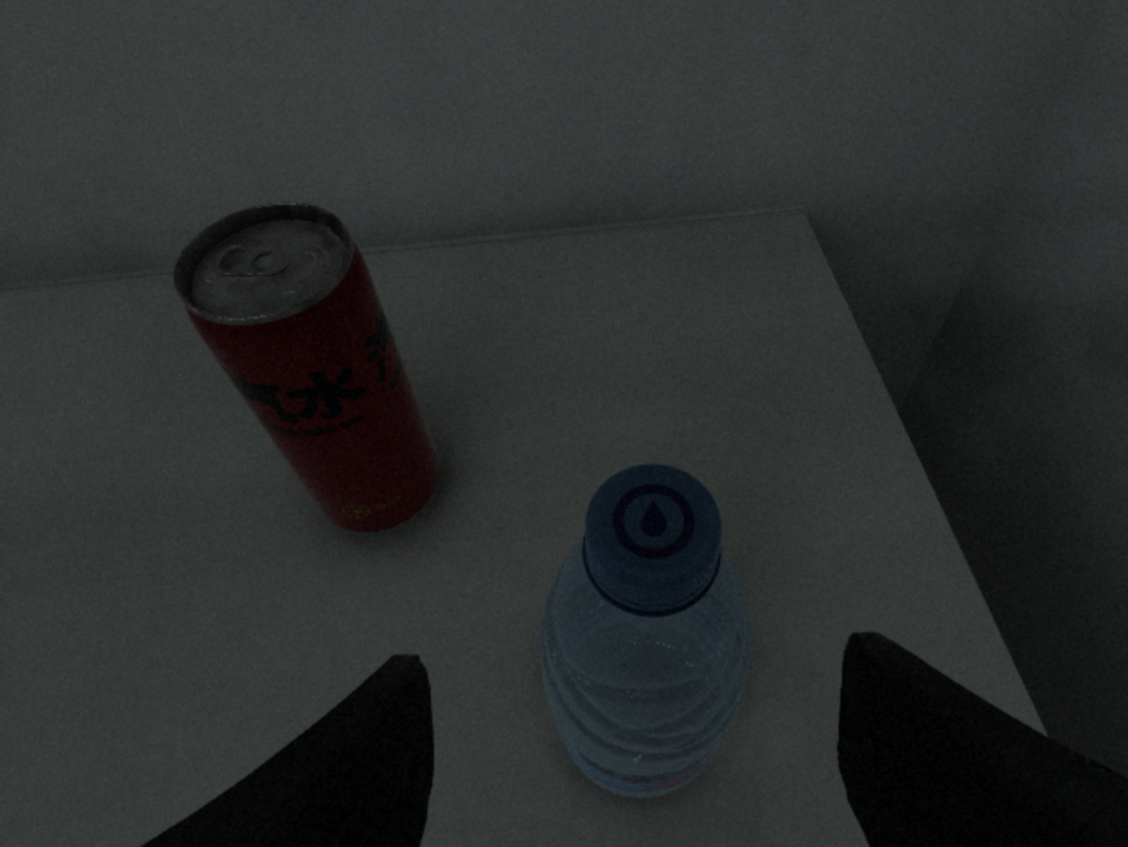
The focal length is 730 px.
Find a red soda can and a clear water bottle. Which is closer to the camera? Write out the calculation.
Red soda can: at (330, 392), depth ≈ 25.0 cm
Clear water bottle: at (633, 696), depth ≈ 18.4 cm
Depths: 18.4 < 25.0
Closer: clear water bottle
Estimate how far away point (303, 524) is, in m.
0.340
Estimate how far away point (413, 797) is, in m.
0.098
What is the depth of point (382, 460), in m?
0.292
